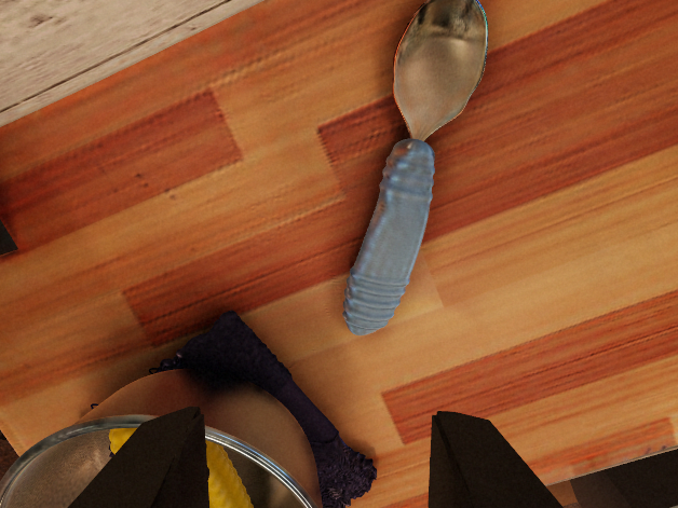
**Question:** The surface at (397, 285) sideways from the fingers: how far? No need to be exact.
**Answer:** Roughly 0.03 metres right for the surface at (397, 285).

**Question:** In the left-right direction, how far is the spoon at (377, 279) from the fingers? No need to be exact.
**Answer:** It's 0.02 metres right.

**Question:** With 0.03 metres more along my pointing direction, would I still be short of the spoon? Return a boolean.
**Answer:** True

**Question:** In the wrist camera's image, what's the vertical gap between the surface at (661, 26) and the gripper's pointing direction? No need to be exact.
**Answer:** Nudge it 0.10 metres up.

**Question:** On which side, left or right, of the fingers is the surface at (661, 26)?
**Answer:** Right, I think.

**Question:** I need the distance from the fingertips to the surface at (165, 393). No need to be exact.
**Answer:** roughly 0.08 metres

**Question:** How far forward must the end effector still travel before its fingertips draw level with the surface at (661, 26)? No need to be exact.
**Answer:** About 0.09 metres, forward only.

